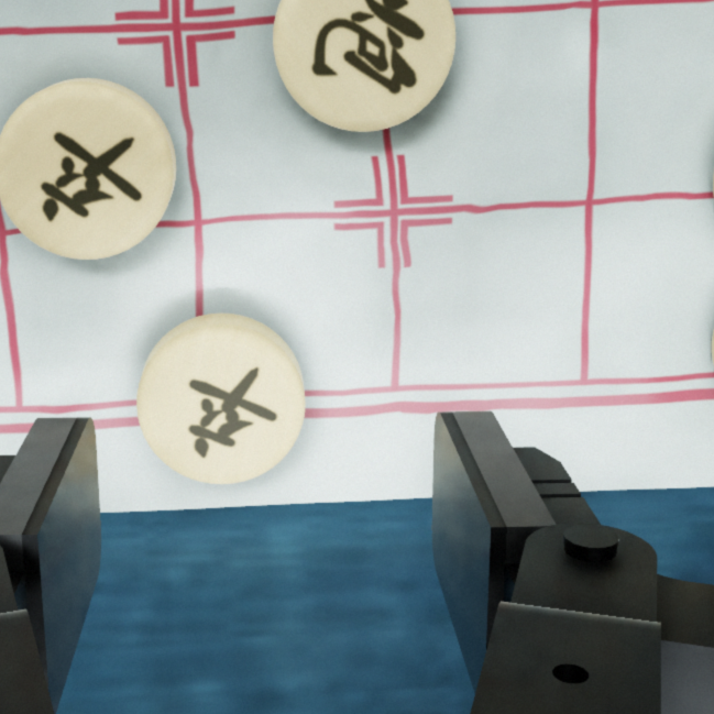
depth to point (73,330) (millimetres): 186
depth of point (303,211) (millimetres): 183
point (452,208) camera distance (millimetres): 184
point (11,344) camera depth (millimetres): 186
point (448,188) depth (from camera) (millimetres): 183
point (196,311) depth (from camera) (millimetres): 187
